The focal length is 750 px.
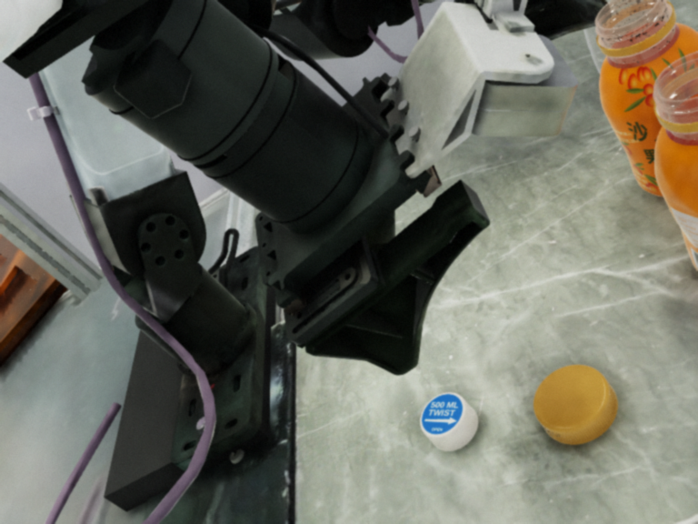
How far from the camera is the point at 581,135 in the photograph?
535mm

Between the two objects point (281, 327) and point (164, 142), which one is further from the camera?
point (281, 327)

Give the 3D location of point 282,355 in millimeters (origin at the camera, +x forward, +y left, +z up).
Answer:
(560, 50, -70)

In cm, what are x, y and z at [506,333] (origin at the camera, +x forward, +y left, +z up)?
(45.0, -9.5, -4.3)

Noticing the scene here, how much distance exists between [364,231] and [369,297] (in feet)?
0.09

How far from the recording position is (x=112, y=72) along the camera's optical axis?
0.872 ft

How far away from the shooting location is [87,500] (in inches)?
23.00

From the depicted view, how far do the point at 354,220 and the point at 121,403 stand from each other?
423mm

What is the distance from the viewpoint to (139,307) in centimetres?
51.3

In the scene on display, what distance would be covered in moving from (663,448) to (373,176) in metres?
0.19

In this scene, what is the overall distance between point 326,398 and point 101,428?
0.658ft

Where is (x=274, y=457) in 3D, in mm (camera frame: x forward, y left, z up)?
(491, 49, -128)

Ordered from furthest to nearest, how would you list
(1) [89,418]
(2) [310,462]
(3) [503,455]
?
1. (1) [89,418]
2. (2) [310,462]
3. (3) [503,455]

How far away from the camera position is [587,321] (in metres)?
0.42

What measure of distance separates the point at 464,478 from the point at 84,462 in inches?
12.35

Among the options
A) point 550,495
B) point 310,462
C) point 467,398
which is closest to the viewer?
point 550,495

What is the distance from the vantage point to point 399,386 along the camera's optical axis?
472mm

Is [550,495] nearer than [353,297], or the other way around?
[353,297]

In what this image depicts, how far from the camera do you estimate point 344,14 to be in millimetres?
535

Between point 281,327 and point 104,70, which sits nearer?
point 104,70

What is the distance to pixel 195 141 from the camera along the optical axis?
280 mm

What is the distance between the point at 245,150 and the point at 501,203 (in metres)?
0.29

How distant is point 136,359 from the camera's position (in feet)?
2.09
